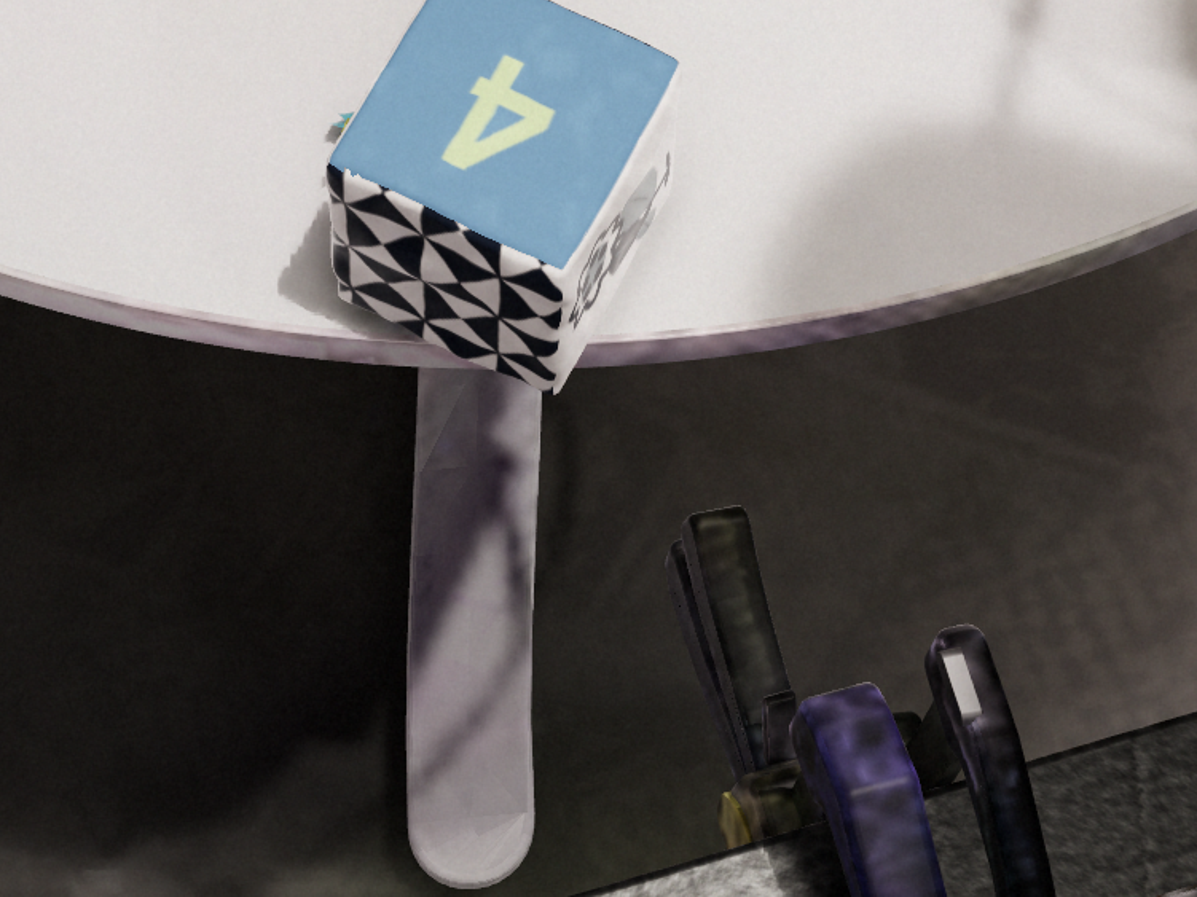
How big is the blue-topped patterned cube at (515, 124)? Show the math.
True size ≈ 10.5 cm
Edges: (413, 332), (571, 11)
Size in pixels = √((571 − 413)² + (332 − 11)²) = 358 px
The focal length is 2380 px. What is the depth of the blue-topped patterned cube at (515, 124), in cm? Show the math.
Depth = focal length × true size ÷ size in pixels = 2380 × 10.5 ÷ 358 = 69.8 cm
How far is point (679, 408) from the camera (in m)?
1.501
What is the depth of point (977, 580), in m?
1.445
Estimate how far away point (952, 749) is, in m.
0.581
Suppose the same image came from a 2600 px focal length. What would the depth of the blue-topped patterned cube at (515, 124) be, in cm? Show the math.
Depth = focal length × true size ÷ size in pixels = 2600 × 10.5 ÷ 358 = 76.3 cm
